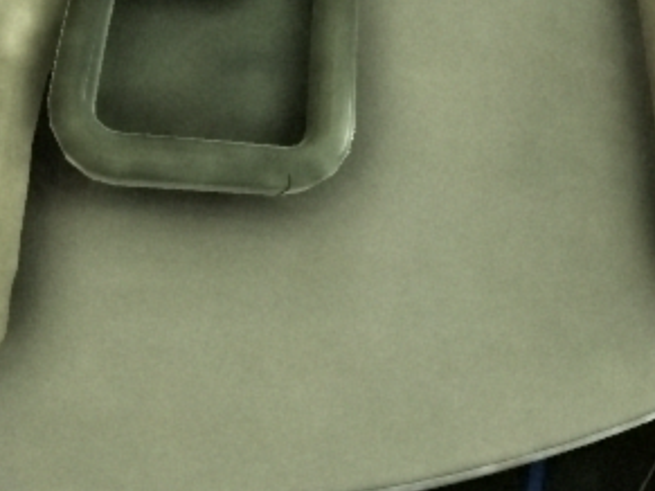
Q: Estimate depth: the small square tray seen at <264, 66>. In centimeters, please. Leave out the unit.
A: 7.1
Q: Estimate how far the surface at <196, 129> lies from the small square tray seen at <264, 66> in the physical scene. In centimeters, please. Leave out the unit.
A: 1.4
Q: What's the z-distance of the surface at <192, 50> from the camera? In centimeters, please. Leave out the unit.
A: 6.7
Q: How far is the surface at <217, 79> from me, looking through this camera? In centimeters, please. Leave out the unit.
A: 6.8
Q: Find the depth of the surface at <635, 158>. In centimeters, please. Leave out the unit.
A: 10.9
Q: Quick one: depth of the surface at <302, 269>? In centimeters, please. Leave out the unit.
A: 7.6
